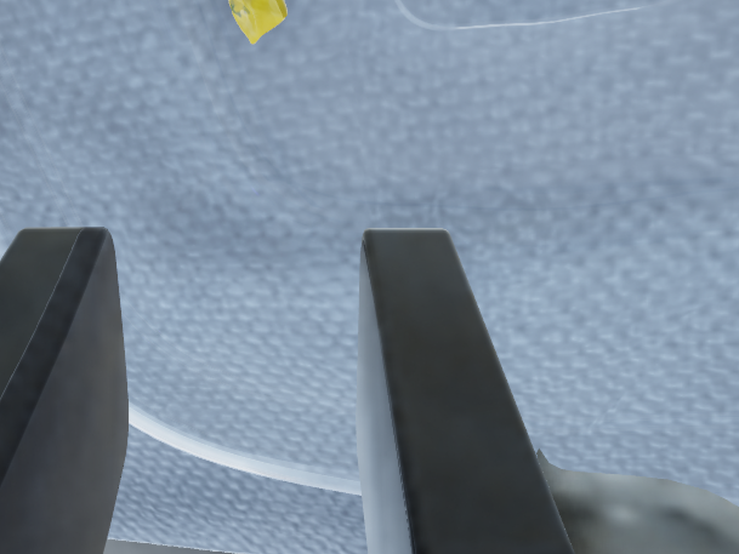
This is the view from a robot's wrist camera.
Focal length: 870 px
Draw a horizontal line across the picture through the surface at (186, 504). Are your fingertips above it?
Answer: Yes.
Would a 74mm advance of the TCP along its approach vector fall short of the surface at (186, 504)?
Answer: Yes
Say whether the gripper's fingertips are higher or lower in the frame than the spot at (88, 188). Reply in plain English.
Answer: In the frame, the gripper's fingertips appear lower than the spot at (88, 188).
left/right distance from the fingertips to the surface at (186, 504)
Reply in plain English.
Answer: Seen from the wrist camera, the surface at (186, 504) is offset from the fingertips by 2.3cm left.
